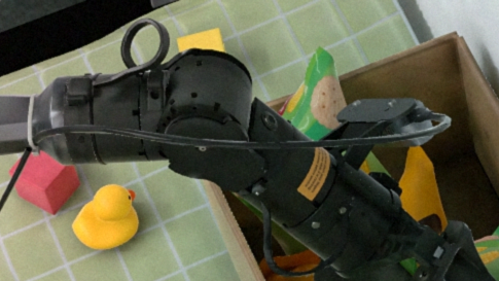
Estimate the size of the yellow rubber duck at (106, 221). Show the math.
Physical span ≈ 5.5 cm
Edges: (86, 245), (133, 192)
Span in the image = √((133 − 86)² + (245 − 192)²) = 71 px
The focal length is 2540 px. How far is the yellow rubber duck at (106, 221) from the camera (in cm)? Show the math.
Distance = focal length × physical span / span in the image = 2540 × 5.5 / 71 = 196.8 cm
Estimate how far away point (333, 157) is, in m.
1.646
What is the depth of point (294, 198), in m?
1.620
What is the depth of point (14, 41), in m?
3.012
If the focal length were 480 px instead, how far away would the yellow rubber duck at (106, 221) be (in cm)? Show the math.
Distance = focal length × physical span / span in the image = 480 × 5.5 / 71 = 37.2 cm
